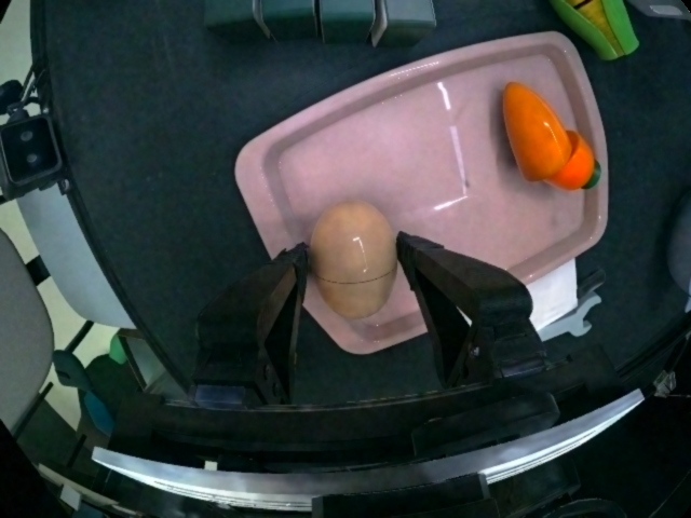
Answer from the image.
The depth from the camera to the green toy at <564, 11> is 8.9 cm.
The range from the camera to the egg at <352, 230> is 12.1 cm.
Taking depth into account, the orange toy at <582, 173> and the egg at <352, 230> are 12.8 cm apart.
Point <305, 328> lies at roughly 19.2 cm from the camera.
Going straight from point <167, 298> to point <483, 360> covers 19.4 cm.
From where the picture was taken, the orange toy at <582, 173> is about 11.5 cm away.
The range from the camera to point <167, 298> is 17.8 cm.
